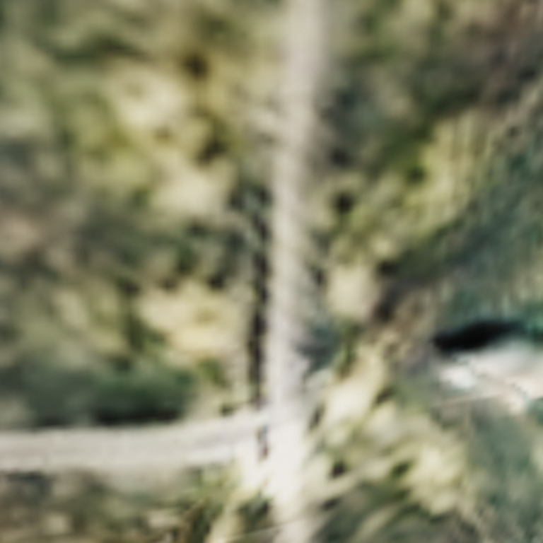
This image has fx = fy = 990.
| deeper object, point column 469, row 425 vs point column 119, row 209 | point column 469, row 425 |
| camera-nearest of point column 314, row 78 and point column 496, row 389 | point column 314, row 78 |
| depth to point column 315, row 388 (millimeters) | 279 |
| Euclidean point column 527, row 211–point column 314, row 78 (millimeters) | 87 |
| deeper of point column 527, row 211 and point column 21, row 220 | point column 527, row 211 |
